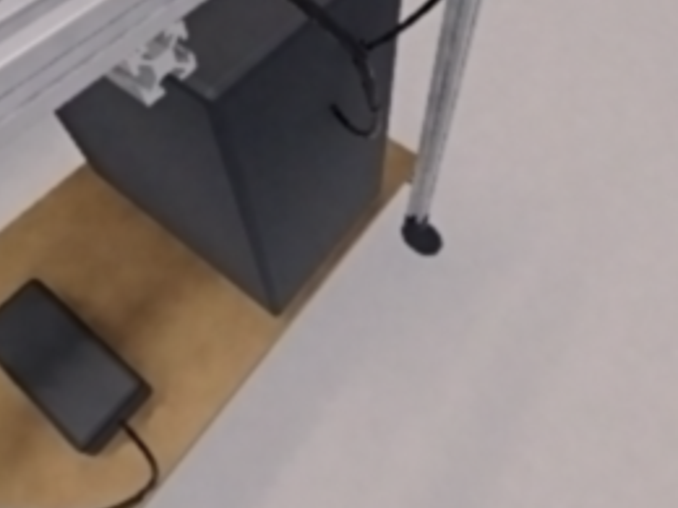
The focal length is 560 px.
In camera coordinates, the spot at 95,392 has a depth of 454 millimeters.
From the viewpoint of this photo, the spot at 183,9 is 146 millimeters away.
In this image, the depth of the spot at 123,131 is roughly 368 millimeters.
The spot at 202,392 is more remote from the camera than the spot at 392,61 by 115 millimeters.
The distance between the lens and the spot at 53,506 is 462 millimeters.
The vector from the spot at 202,392 to the spot at 123,131 has a length of 226 millimeters.
